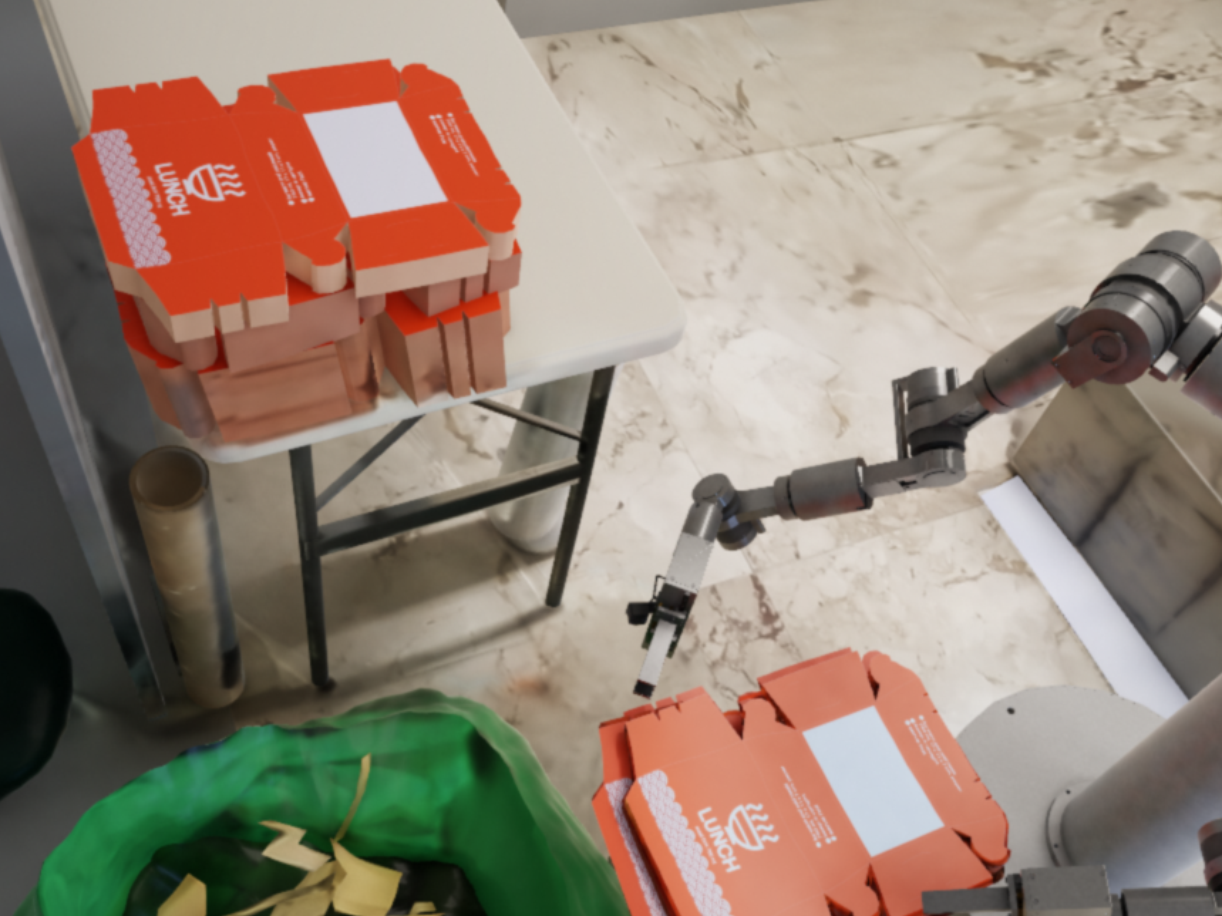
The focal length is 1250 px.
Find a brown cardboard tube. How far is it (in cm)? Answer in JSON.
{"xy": [179, 507], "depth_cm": 152.9}
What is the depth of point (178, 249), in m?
1.228
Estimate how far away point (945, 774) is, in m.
1.529
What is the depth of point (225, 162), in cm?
130.7
